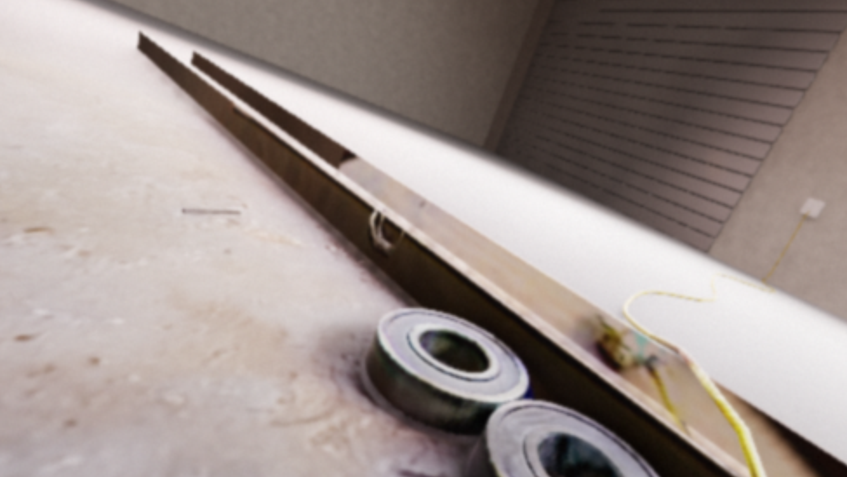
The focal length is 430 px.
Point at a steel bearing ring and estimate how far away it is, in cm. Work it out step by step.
Position in the image: (393, 342)
Edge pixels: (372, 336), (506, 403)
Span in the image = √((506 - 372)² + (403 - 336)²) = 150 px
Real span ≈ 8.3 cm
Depth = focal length × real span / span in the image = 430 × 8.3 / 150 = 23.8 cm
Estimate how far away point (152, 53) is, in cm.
105.5
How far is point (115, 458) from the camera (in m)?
0.153
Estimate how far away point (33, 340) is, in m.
0.186
